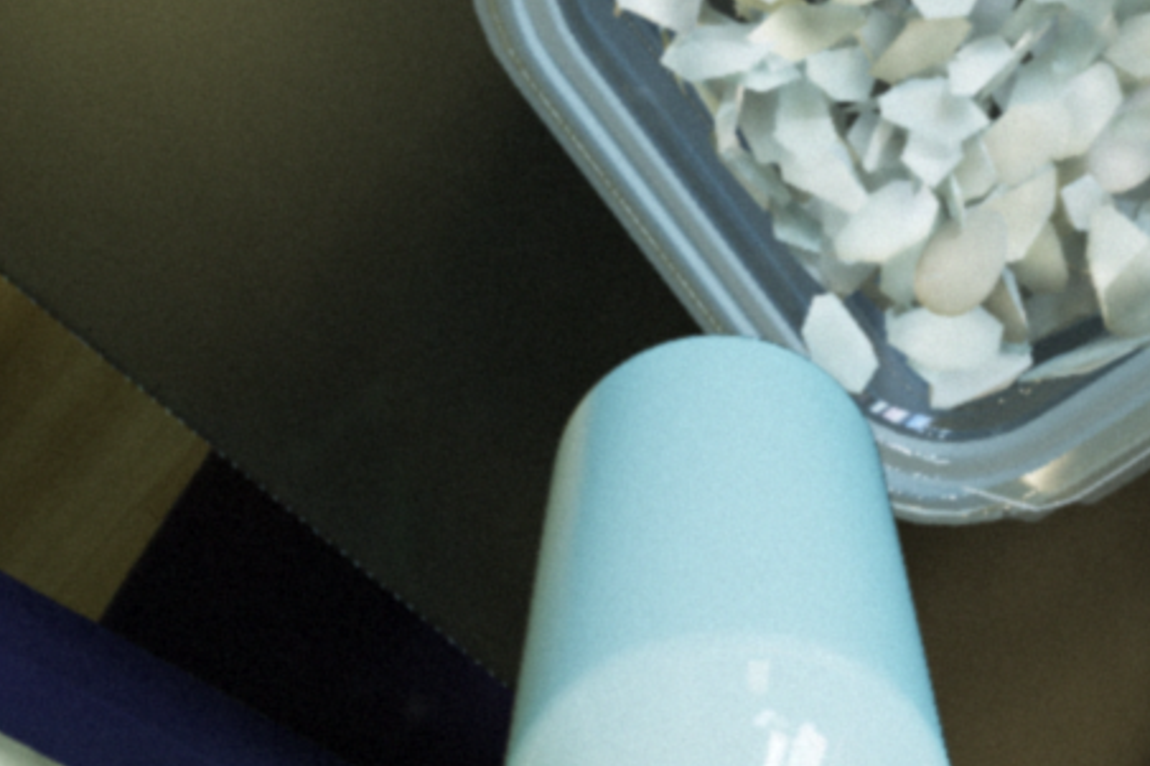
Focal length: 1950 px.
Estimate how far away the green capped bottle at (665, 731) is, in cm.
19.8
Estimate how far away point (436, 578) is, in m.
0.416
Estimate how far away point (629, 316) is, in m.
0.390
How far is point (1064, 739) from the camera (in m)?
0.428
